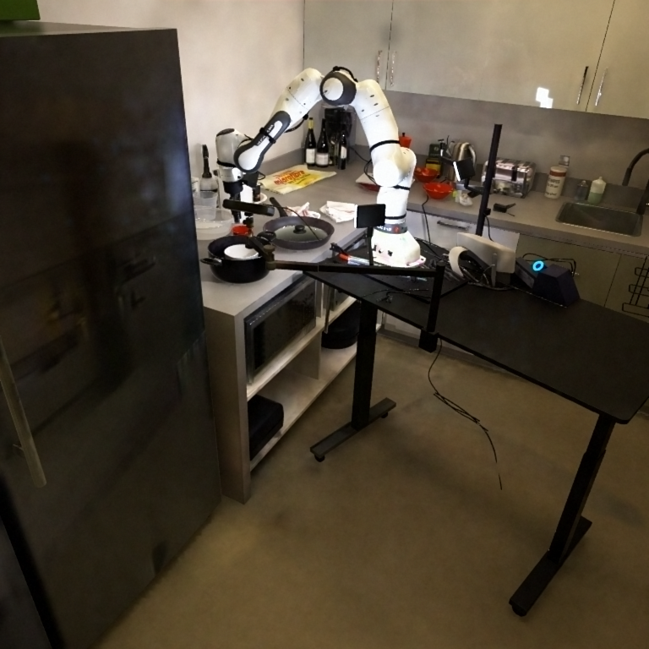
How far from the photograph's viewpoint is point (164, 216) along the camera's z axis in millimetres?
1535

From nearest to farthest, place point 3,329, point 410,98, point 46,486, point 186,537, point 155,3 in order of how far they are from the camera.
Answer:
1. point 3,329
2. point 46,486
3. point 186,537
4. point 155,3
5. point 410,98

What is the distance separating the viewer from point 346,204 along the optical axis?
286.9 centimetres

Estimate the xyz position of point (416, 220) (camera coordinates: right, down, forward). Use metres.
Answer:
(0.498, -0.562, 3.042)

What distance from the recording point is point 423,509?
2361 mm

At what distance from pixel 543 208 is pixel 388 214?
4.464ft

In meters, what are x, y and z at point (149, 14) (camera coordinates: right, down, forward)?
(-0.695, -1.233, 2.229)

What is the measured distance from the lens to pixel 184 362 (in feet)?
5.869

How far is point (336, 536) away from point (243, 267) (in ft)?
3.684

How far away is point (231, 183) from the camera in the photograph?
2114 mm

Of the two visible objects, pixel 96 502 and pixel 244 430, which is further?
pixel 244 430

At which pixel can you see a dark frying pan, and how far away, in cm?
(301, 245), 232.9 cm

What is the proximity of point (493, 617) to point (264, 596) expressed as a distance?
80.6 cm

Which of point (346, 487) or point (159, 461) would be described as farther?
point (346, 487)

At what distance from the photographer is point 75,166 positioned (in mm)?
1242

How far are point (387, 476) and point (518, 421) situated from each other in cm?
82.2

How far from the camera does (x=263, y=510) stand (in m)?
2.327

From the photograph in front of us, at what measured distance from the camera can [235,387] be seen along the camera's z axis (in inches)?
80.47
